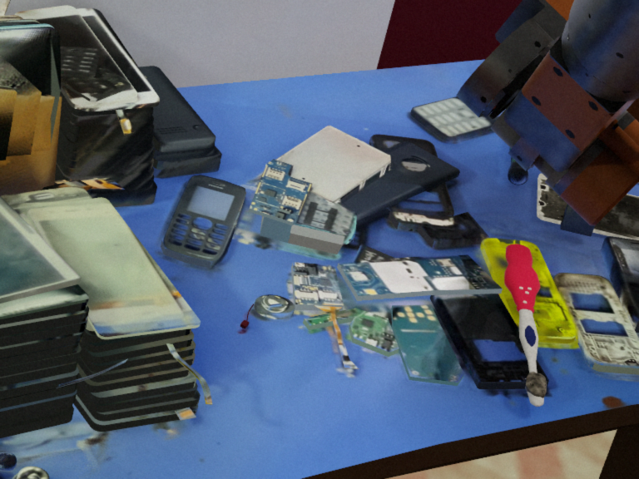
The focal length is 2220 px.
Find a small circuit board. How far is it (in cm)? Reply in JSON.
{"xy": [309, 289], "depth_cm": 150.0}
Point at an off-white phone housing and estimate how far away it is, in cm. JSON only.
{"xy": [597, 299], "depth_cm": 156.4}
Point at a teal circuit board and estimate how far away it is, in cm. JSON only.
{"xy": [408, 323], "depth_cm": 149.7}
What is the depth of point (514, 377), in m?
1.46
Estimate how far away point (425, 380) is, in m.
1.45
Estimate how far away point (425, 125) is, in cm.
172.7
